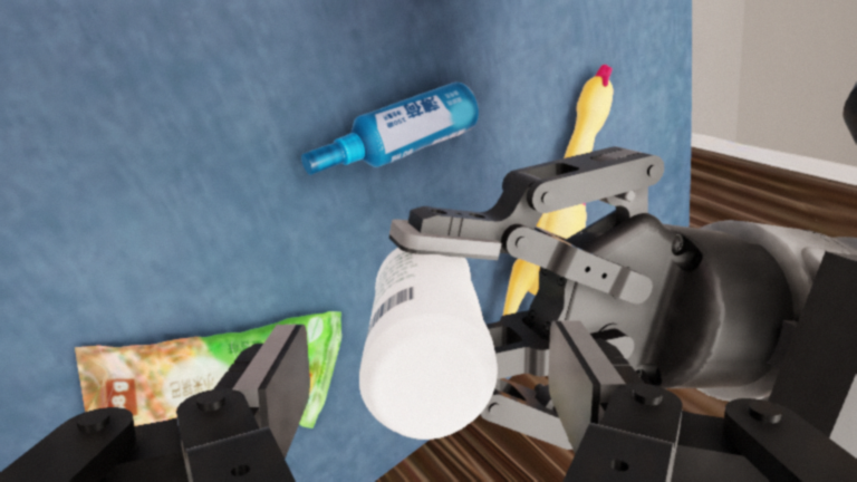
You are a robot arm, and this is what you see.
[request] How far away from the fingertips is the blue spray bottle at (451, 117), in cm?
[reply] Approx. 36 cm
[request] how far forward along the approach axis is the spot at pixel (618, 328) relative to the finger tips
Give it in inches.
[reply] Approx. 3 in
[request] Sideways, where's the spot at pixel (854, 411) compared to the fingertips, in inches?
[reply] 6 in to the right
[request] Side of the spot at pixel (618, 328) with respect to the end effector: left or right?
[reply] Right
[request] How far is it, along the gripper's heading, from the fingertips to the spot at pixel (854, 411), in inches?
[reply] Approx. 2 in
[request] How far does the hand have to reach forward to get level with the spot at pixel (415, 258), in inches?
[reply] Approx. 2 in
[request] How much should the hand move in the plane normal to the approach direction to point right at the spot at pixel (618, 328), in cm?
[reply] 8 cm to the right / 3 cm down
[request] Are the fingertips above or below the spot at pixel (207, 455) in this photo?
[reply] Above
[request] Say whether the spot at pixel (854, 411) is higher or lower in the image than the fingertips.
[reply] Lower
